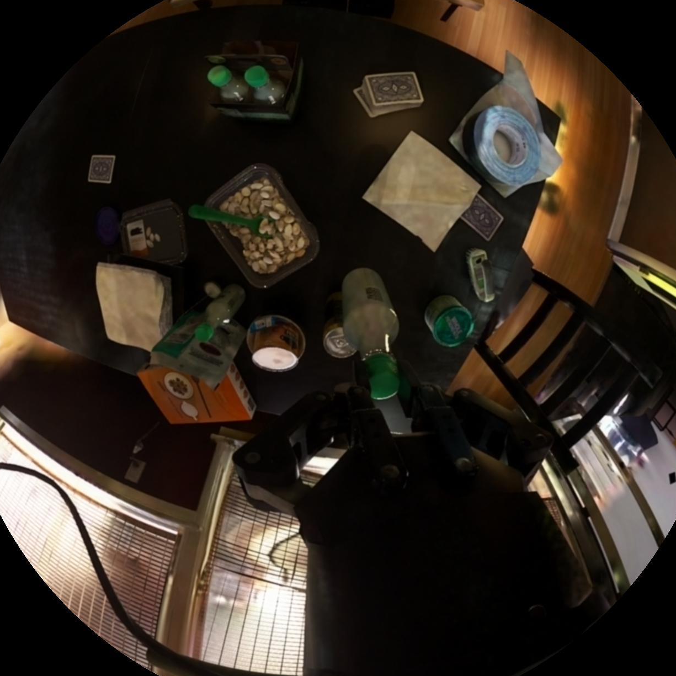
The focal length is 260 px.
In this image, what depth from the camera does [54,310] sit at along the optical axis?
1.616 feet

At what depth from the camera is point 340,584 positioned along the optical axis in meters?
0.036

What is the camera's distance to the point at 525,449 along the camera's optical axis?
0.080 meters

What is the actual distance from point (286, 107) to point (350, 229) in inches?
9.45

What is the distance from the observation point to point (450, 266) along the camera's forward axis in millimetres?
478

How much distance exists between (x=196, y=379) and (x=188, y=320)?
160 mm

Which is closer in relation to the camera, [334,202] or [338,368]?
[334,202]

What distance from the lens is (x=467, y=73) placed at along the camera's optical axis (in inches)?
10.46

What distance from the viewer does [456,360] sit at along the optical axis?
1.965ft

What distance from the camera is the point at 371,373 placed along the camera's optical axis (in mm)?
160

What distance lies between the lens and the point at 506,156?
1.148ft

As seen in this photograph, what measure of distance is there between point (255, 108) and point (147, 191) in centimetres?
29.7

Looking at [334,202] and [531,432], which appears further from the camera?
[334,202]

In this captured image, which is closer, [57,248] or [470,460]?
[470,460]

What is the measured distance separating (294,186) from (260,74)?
8.74 inches

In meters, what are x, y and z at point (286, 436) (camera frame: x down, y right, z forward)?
(0.038, -0.020, 0.095)

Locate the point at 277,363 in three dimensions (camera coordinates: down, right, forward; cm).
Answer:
(4.9, -11.5, 49.2)
